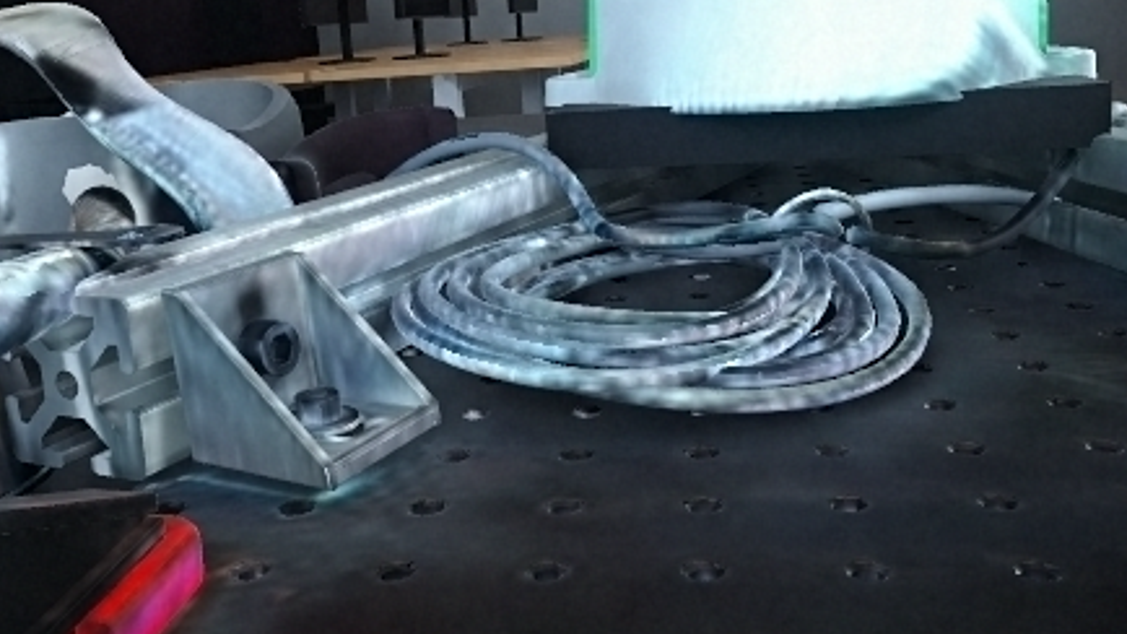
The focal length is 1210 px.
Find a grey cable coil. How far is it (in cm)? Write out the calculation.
Location: (595, 339)
Edges: (392, 305), (929, 330)
Apparent size = √((929 - 392)² + (330 - 305)²) = 538 px
Physical size ≈ 12.8 cm
Distance from the camera = focal length × physical size / apparent size = 1210 × 12.8 / 538 = 28.8 cm
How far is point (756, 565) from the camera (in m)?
0.19
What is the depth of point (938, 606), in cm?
17.7
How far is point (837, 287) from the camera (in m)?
0.33
